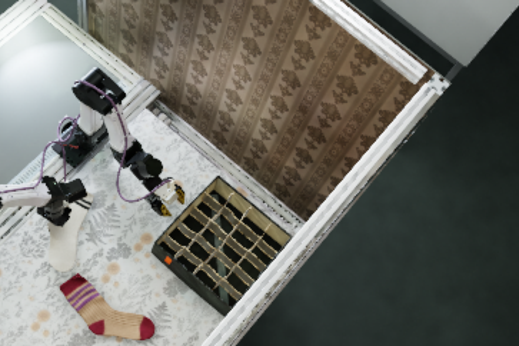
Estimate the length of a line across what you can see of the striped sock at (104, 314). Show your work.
Physical span ≈ 30.4 cm
Opposite edges: (58, 286), (141, 338)
Span in the image = √((141 - 58)² + (338 - 286)²) = 98 px
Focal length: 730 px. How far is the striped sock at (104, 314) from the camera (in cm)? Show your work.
Depth = focal length · physical span / span in the image = 730 · 30.4 / 98 = 226.4 cm
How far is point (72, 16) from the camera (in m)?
3.467
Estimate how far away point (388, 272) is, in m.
3.324
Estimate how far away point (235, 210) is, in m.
2.439
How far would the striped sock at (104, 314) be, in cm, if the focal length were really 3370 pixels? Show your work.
Depth = focal length · physical span / span in the image = 3370 · 30.4 / 98 = 1045.4 cm
